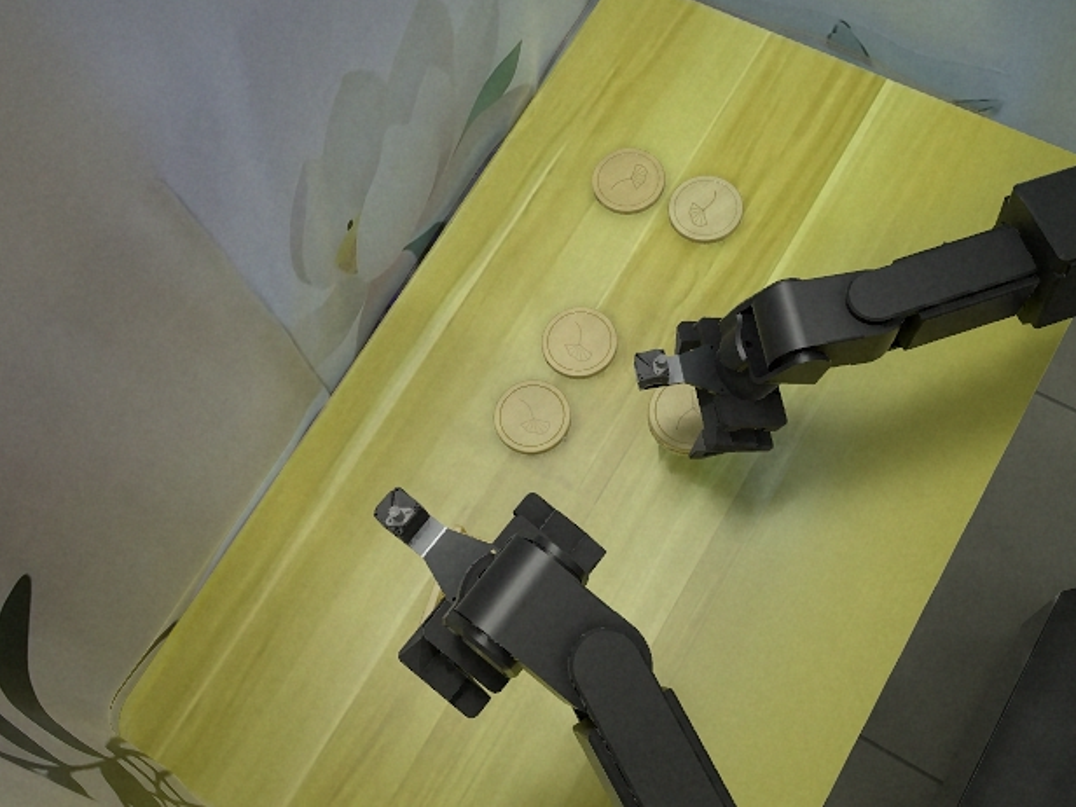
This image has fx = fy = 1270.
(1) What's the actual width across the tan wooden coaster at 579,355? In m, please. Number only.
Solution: 0.08
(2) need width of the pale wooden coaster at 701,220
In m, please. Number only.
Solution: 0.08
